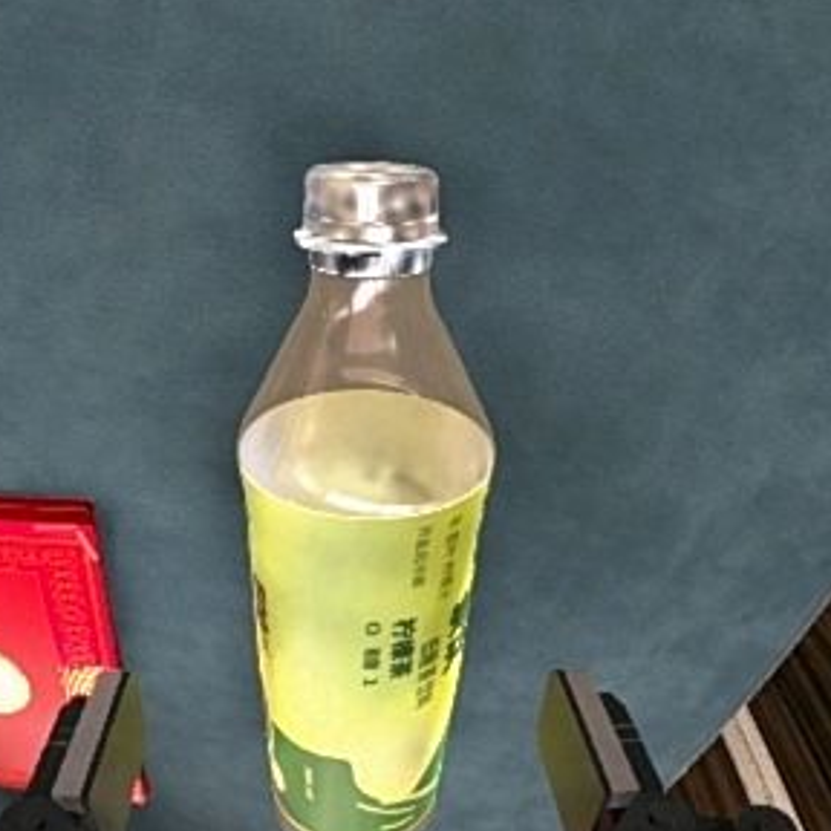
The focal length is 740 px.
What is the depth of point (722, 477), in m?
0.218
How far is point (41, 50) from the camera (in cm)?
15.2
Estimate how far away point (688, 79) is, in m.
0.154
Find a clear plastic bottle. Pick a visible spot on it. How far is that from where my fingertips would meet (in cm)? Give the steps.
Where the fingertips would meet: at (343, 689), depth ≈ 15.3 cm
Clear plastic bottle: at (367, 696), depth ≈ 18.2 cm
Forward = object depth - fingertip depth = 18.2 - 15.3 = 2.9 cm
Right of the fingertips ≈ 0.7 cm
Down from the fingertips ≈ 1.0 cm
Straight-line distance = √(forward² + right² + down²) = √(2.9² + 0.7² + 1.0²) = 3.1 cm
